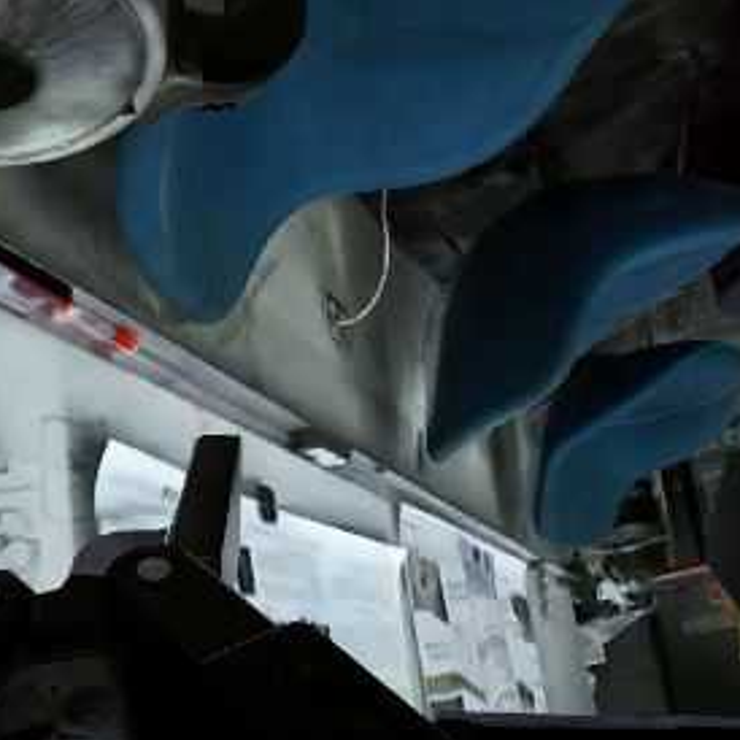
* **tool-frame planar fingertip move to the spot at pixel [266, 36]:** left by 40 mm / up by 56 mm
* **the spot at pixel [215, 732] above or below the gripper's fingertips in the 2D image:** below
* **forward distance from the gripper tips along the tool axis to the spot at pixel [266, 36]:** 247 mm
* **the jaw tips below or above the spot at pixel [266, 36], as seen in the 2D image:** below
